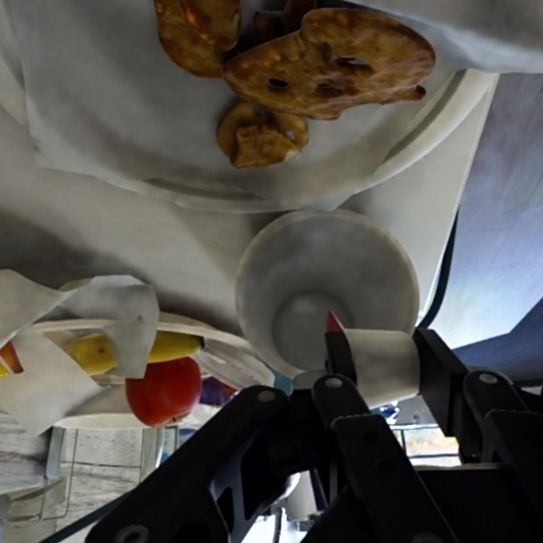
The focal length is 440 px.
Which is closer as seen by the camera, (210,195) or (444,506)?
(444,506)

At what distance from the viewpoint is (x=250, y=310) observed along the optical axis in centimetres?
22.7

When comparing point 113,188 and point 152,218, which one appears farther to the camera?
point 152,218

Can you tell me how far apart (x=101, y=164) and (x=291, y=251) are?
0.12 m

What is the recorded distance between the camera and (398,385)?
0.511ft

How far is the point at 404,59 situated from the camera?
10.4 cm

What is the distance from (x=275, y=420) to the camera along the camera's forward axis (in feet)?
0.36

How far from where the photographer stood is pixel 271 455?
112 mm

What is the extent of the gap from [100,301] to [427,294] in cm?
23.5

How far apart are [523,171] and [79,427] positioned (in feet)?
5.50

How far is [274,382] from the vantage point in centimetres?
49.8

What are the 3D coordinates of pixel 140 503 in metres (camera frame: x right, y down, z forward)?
(-0.024, 0.042, 0.081)

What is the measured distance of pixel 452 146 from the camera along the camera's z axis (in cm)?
18.1

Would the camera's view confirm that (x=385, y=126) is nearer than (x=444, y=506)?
No

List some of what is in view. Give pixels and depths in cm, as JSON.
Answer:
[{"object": "golden-brown snack", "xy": [378, 46], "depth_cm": 10.1}, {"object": "crumpled white napkin", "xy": [3, 305], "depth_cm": 21.5}]

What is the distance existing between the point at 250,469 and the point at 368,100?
109 millimetres

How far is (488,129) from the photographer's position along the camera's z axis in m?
1.41

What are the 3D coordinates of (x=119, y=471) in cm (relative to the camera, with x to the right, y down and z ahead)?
(-26.2, 34.6, 78.0)
